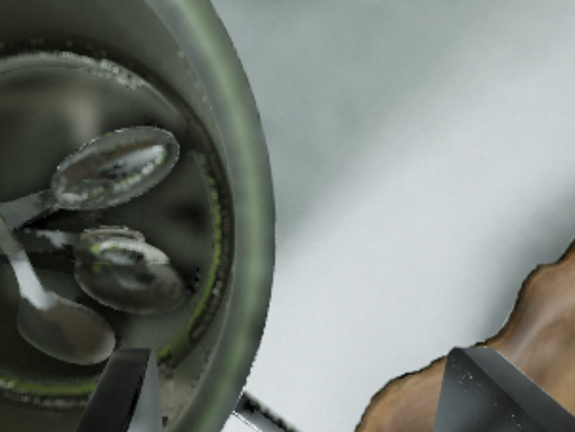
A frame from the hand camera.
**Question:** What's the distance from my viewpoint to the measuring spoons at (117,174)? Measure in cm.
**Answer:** 19.4 centimeters

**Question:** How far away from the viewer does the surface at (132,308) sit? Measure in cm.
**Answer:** 18.7 centimeters

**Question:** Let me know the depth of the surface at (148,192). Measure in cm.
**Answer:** 19.7 centimeters

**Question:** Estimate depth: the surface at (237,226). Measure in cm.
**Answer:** 10.6 centimeters

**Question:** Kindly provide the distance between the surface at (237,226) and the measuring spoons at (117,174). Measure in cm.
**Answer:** 10.8 centimeters

